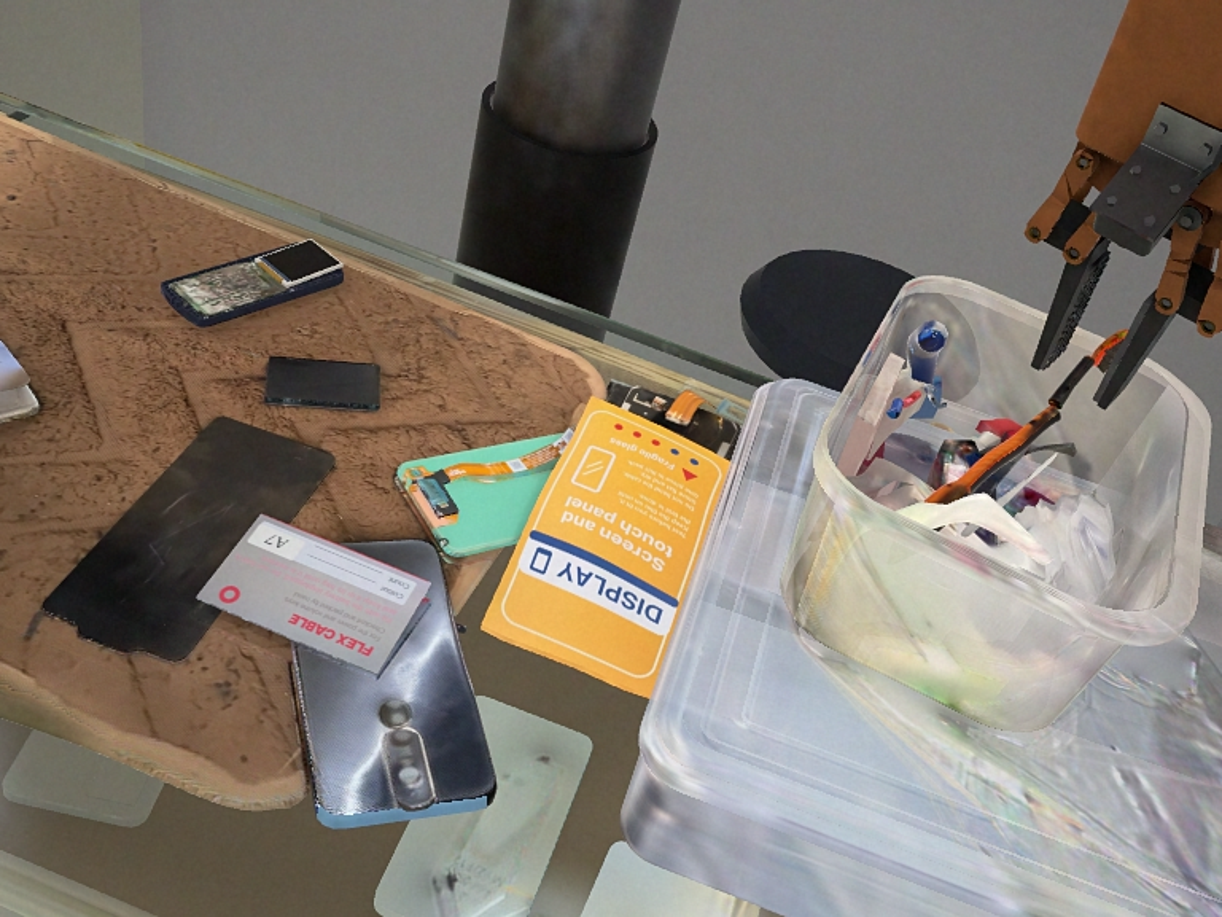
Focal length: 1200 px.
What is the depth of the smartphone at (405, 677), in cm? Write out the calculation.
True span ≈ 7.9 cm
Opposite edges: (297, 692), (467, 669)
Span in pixels = √((467 − 297)² + (692 − 669)²) = 172 px
Depth = focal length × true span ÷ span in pixels = 1200 × 7.9 ÷ 172 = 55.1 cm
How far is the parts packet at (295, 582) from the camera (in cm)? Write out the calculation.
True span ≈ 9.5 cm
Opposite edges: (228, 555), (403, 628)
Span in pixels = √((403 − 228)² + (628 − 555)²) = 190 px
Depth = focal length × true span ÷ span in pixels = 1200 × 9.5 ÷ 190 = 60.0 cm
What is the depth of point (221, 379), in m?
0.705
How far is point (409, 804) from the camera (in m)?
0.511
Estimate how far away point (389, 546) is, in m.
0.622
